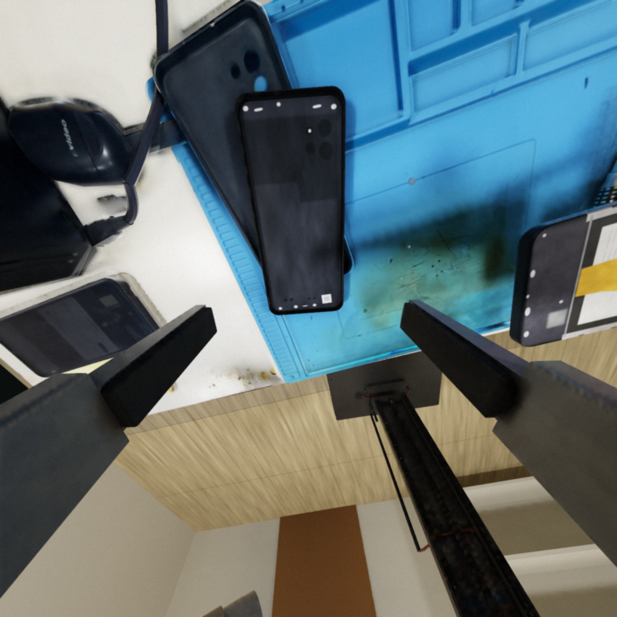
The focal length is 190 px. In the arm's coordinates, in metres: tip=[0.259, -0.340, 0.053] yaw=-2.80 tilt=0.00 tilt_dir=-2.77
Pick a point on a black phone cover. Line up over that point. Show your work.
Black phone cover: pixel (308, 133)
Going straight down, the gripper lands at: (306, 268)
Gap right in the image ≈ 0.004 m
Gap up in the image ≈ 0.100 m
Image right, in the arm's axes = (cos(yaw), sin(yaw)) = (cos(-2.80), sin(-2.80)) = (-0.942, -0.335)
Image up, in the arm's axes = (-sin(yaw), cos(yaw)) = (0.335, -0.942)
Move = gap right × image right + gap up × image up = 0.004 × (-0.942, -0.335) + 0.100 × (0.335, -0.942) = (0.030, -0.096) m
Goal = tip + move = (0.259, -0.340) + (0.030, -0.096) = (0.289, -0.436) m
Length of the move = √(0.030² + (-0.096)²) = 0.101 m
Lined up to begin with (within 0.02 m)? 0.101 ≥ 0.02, so no
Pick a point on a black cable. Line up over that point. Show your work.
Black cable: pixel (104, 235)
Going straight down, the gripper lands at: (306, 268)
Gap right in the image ≈ -0.176 m
Gap up in the image ≈ 0.032 m
Image right, in the arm's axes = (cos(yaw), sin(yaw)) = (cos(-2.80), sin(-2.80)) = (-0.942, -0.335)
Image up, in the arm's axes = (-sin(yaw), cos(yaw)) = (0.335, -0.942)
Move = gap right × image right + gap up × image up = -0.176 × (-0.942, -0.335) + 0.032 × (0.335, -0.942) = (0.177, 0.029) m
Goal = tip + move = (0.259, -0.340) + (0.177, 0.029) = (0.436, -0.311) m
Length of the move = √(0.177² + 0.029²) = 0.179 m
Lined up to begin with (within 0.02 m)? 0.179 ≥ 0.02, so no
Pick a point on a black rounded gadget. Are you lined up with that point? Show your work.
Black rounded gadget: pixel (46, 134)
Going straight down, the gripper lands at: (306, 268)
Gap right in the image ≈ -0.181 m
Gap up in the image ≈ 0.098 m
Image right, in the arm's axes = (cos(yaw), sin(yaw)) = (cos(-2.80), sin(-2.80)) = (-0.942, -0.335)
Image up, in the arm's axes = (-sin(yaw), cos(yaw)) = (0.335, -0.942)
Move = gap right × image right + gap up × image up = -0.181 × (-0.942, -0.335) + 0.098 × (0.335, -0.942) = (0.203, -0.032) m
Goal = tip + move = (0.259, -0.340) + (0.203, -0.032) = (0.462, -0.372) m
Length of the move = √(0.203² + (-0.032)²) = 0.206 m
Lined up (within 0.02 m)? 0.206 ≥ 0.02, so no
